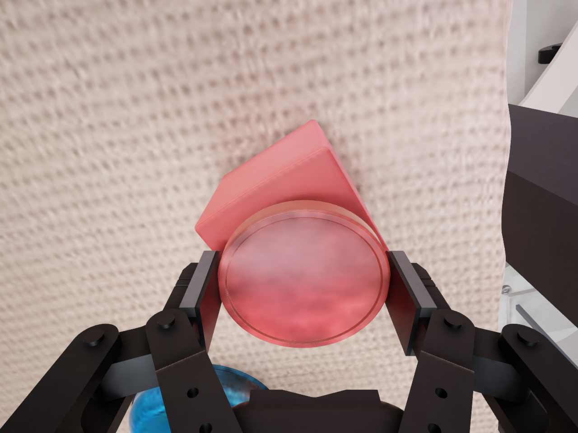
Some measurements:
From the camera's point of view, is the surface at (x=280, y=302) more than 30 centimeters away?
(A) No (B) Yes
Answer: A
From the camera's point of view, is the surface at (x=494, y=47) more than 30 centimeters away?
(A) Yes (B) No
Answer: B
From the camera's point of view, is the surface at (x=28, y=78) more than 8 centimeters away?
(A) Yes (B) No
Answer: A
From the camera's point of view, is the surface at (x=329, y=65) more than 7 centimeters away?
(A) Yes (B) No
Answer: A
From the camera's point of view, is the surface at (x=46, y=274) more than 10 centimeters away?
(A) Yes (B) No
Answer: A
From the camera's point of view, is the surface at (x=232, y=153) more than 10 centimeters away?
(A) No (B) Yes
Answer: B
